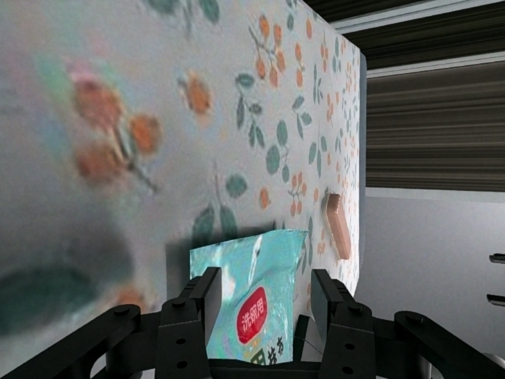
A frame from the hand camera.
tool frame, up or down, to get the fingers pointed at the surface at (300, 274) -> down
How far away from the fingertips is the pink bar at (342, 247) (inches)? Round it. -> 18
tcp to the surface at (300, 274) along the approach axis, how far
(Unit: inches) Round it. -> 10
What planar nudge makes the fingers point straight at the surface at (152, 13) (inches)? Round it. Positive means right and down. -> -2, -6
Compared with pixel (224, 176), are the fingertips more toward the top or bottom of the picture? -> bottom
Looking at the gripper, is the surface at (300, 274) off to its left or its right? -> right
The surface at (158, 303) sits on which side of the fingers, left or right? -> left
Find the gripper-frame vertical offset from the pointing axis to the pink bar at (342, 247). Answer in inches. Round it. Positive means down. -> 4
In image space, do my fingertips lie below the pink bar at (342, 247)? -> yes
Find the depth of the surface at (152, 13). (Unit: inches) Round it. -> 6
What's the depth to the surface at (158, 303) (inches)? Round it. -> 6
